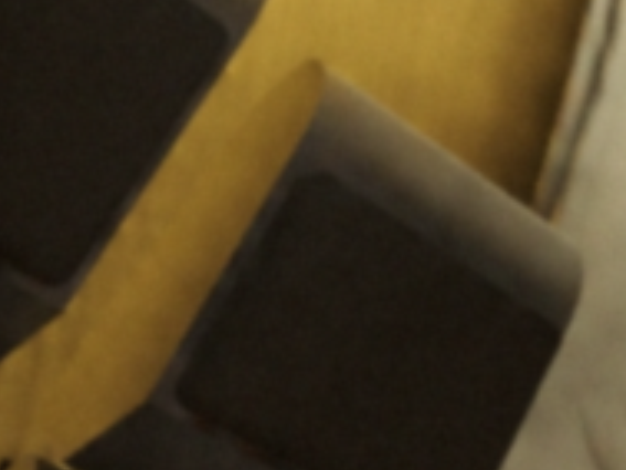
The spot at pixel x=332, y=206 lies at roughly 7.6 cm from the camera.
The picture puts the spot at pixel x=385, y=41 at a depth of 20.3 cm.
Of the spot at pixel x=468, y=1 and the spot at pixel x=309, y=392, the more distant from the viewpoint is the spot at pixel x=468, y=1.
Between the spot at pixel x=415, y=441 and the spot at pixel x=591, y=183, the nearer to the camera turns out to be the spot at pixel x=415, y=441.
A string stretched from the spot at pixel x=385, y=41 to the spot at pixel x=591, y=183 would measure 4.4 cm.
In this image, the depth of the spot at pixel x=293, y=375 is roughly 7.5 cm.
